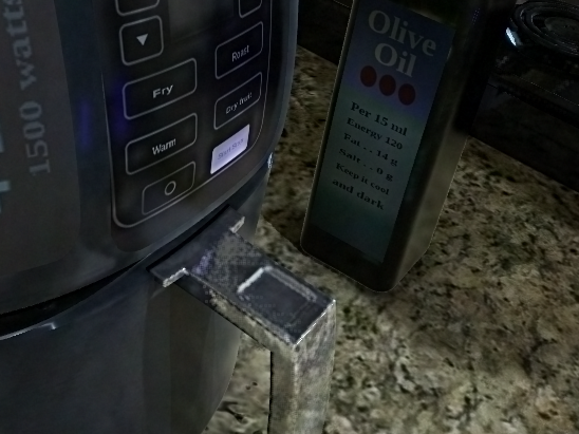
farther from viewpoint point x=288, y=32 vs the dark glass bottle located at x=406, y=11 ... the dark glass bottle located at x=406, y=11
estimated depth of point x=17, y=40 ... 21 centimeters
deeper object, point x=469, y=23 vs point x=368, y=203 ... point x=368, y=203
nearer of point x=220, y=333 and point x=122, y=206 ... point x=122, y=206
